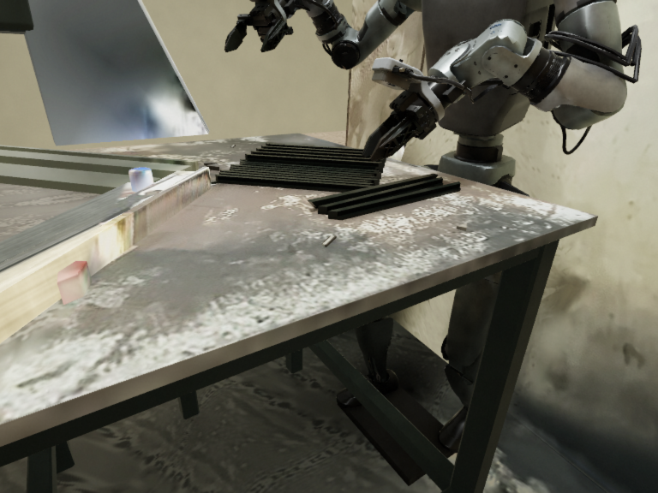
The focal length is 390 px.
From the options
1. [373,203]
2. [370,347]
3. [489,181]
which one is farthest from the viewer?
[370,347]

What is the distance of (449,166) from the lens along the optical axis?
820 mm

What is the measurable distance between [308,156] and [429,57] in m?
0.305

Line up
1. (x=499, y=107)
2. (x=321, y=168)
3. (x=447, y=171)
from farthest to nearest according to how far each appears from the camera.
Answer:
(x=447, y=171)
(x=499, y=107)
(x=321, y=168)

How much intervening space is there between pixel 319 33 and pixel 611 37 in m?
0.530

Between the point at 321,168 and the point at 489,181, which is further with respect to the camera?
the point at 489,181

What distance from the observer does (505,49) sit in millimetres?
489

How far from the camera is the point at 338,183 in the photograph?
557 mm

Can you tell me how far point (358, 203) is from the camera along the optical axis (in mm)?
495

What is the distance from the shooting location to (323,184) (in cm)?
55.6

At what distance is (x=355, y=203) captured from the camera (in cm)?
49.2

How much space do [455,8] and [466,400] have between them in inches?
32.46

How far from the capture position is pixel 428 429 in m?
1.072

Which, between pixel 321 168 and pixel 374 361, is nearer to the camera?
pixel 321 168

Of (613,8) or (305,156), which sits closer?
(613,8)

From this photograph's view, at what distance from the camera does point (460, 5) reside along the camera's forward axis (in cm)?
63.2

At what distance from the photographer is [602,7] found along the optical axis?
50.7cm

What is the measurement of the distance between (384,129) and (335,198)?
0.153 meters

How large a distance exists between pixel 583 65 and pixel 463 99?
9.25 inches

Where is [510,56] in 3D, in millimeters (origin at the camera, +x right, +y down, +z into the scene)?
(225, -236, 492)

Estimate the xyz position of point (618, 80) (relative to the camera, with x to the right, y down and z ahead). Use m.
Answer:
(0.364, -0.209, 0.504)

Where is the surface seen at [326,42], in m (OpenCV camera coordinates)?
(-0.007, -0.438, 0.834)

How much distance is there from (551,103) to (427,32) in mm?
302
